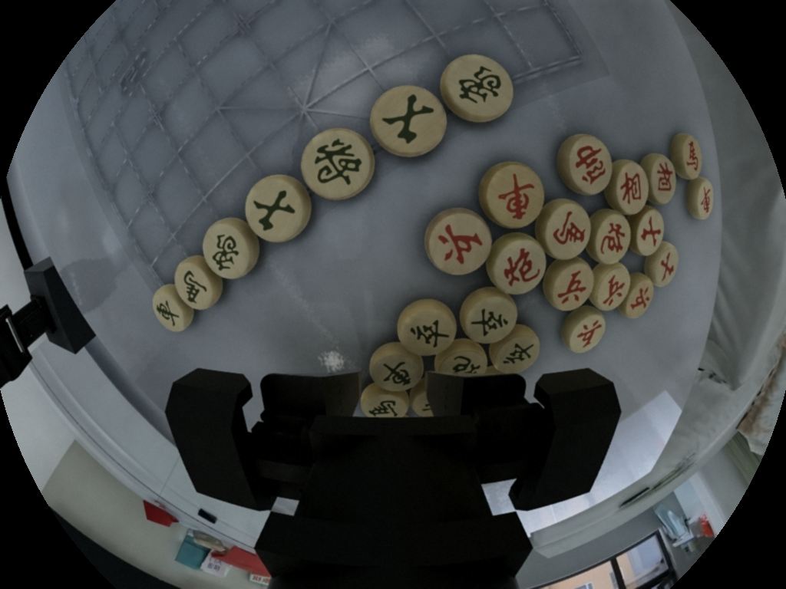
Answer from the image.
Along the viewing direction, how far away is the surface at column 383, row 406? ~19cm.
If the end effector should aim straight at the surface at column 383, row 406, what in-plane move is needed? 1cm left, 3cm down.
